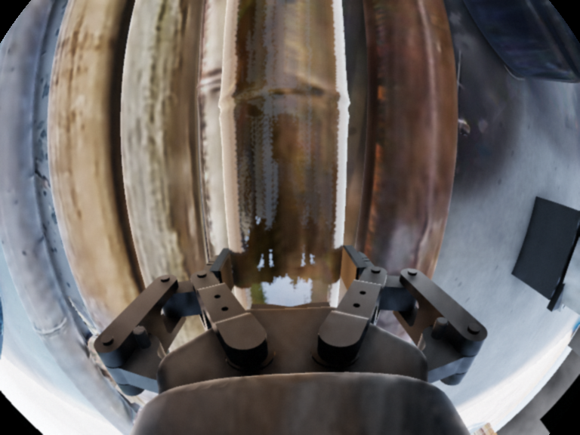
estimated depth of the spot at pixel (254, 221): 0.110 m
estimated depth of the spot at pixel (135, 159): 0.128 m
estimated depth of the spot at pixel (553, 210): 0.192 m
